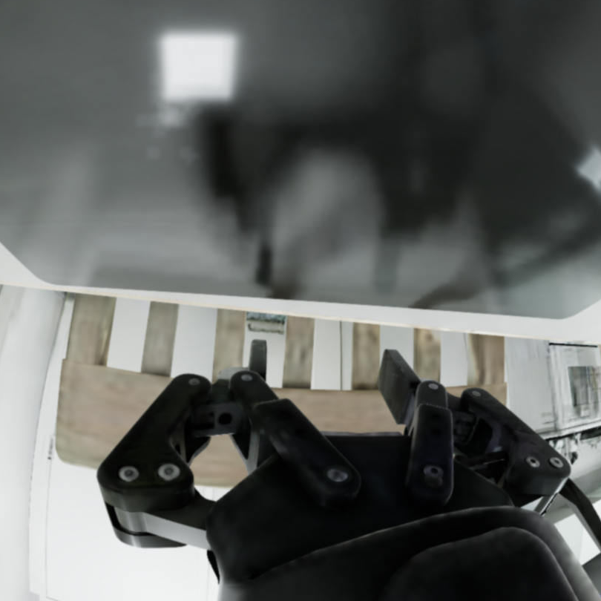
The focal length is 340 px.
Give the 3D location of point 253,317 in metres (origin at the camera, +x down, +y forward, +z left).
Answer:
(0.102, 2.057, 0.287)

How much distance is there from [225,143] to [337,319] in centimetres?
17.2

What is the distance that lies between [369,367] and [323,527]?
0.245 meters

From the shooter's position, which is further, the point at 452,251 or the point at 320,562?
the point at 452,251

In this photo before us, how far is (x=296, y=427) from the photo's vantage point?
87 mm

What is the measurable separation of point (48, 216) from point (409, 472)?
0.449ft

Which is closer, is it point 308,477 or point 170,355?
point 308,477

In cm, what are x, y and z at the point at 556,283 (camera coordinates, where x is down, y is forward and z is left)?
(-0.8, 13.2, -12.3)

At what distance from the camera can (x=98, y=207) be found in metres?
0.090

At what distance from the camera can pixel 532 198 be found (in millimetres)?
84

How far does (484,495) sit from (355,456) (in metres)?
0.039

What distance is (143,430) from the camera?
81mm

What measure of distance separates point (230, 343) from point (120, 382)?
0.104 metres

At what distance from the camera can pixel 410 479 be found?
0.073 meters

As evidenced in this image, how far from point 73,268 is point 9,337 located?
1771mm

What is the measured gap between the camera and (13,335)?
4.235 ft

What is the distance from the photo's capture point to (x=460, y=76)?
2.11 inches

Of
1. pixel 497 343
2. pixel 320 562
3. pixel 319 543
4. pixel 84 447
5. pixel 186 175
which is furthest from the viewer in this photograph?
pixel 497 343

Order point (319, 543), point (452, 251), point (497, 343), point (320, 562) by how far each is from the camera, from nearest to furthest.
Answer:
1. point (320, 562)
2. point (319, 543)
3. point (452, 251)
4. point (497, 343)

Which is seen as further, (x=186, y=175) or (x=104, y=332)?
(x=104, y=332)

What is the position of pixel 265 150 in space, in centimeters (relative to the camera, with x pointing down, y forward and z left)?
(-3.6, 7.5, 0.8)

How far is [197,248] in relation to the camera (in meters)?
0.115

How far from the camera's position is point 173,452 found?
7.6cm
